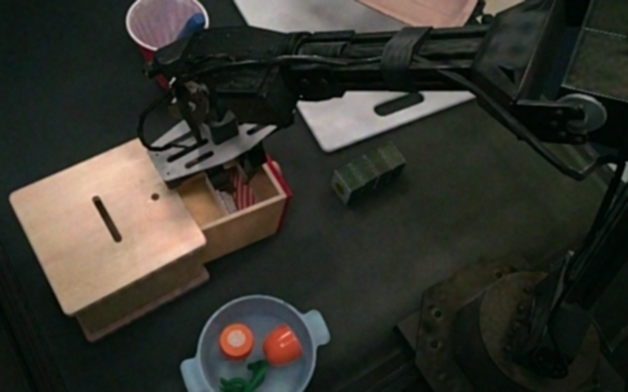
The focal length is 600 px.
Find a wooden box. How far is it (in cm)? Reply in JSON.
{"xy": [84, 220], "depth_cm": 60.2}
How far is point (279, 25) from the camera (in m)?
0.892
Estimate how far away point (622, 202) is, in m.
0.399
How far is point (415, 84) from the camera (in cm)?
37.6
